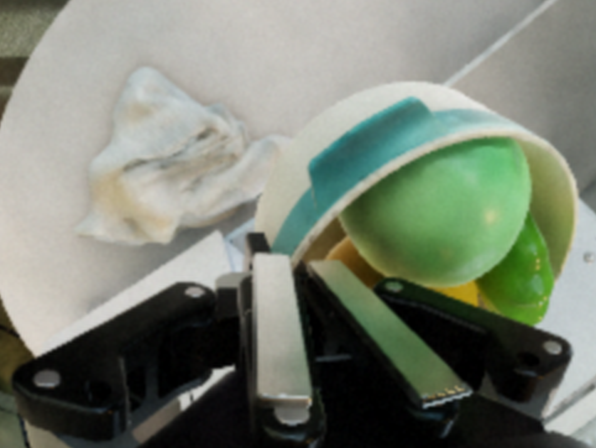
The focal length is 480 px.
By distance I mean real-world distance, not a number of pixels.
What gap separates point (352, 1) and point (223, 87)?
0.495 feet

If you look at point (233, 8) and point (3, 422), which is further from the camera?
point (3, 422)

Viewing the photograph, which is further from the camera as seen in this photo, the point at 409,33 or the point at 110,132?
the point at 409,33

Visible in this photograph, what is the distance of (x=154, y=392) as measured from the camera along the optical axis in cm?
10.7

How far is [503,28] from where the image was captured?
48.7 cm

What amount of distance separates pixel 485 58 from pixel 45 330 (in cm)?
61.1

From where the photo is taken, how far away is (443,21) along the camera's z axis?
461 millimetres

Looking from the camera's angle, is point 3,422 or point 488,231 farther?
point 3,422

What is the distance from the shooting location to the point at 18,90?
0.377 m

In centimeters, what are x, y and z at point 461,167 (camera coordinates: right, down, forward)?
(4.7, -1.5, 13.2)

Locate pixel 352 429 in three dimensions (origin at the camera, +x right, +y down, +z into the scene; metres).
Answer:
(0.011, 0.037, 0.082)

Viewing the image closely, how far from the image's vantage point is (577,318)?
0.231m

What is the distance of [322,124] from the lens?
16.5 centimetres

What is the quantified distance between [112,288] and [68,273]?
0.058m

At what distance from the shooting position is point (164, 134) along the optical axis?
0.391 metres

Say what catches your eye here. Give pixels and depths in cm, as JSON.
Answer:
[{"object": "cloth", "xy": [184, 139], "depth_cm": 38.2}]

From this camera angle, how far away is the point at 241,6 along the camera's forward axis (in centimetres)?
39.5

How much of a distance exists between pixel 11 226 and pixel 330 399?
1.612 feet
